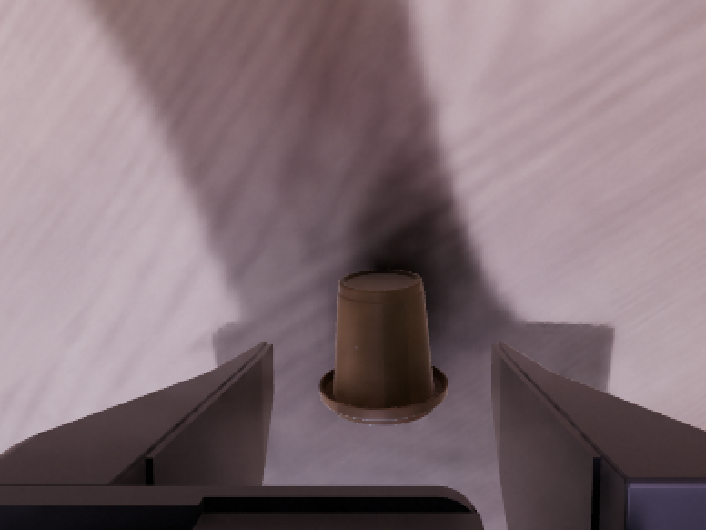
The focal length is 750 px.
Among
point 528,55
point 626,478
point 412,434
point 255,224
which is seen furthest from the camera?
point 412,434

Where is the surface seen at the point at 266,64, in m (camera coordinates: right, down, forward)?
(-0.018, -0.043, 0.163)

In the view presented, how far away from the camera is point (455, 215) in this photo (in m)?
0.18

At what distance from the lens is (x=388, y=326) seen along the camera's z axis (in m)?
0.17

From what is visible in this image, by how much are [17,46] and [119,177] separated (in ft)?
0.11

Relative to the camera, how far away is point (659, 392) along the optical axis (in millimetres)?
196

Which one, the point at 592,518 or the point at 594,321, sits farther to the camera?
the point at 594,321

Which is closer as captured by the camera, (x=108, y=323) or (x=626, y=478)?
(x=626, y=478)

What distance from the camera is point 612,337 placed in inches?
7.43

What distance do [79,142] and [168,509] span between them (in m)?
0.12

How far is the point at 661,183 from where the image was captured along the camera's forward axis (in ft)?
0.55

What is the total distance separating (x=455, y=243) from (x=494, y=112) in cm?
3.3

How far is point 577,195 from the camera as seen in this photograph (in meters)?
0.17

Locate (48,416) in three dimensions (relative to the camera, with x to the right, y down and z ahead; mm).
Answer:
(-85, 42, 213)

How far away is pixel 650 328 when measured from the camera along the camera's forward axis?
0.613ft

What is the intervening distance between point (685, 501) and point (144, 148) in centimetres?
13.6

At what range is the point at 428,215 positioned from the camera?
0.579 ft

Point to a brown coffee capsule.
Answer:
(399,370)
